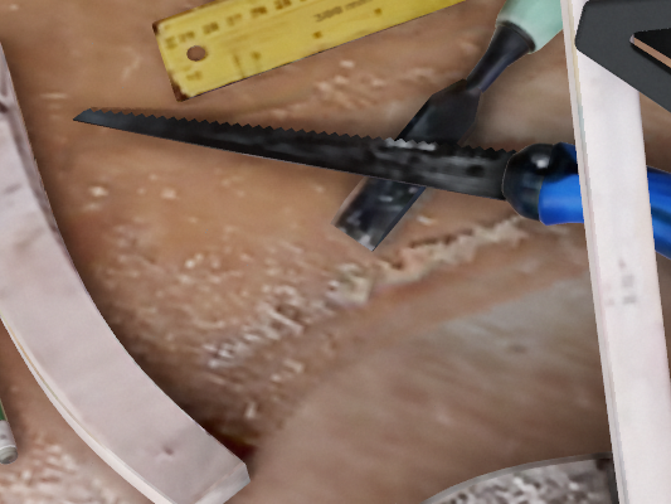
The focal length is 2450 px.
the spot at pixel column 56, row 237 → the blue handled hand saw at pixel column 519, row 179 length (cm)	17.2
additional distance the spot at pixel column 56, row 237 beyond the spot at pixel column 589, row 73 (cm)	18.7
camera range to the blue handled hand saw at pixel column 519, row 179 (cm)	88.8
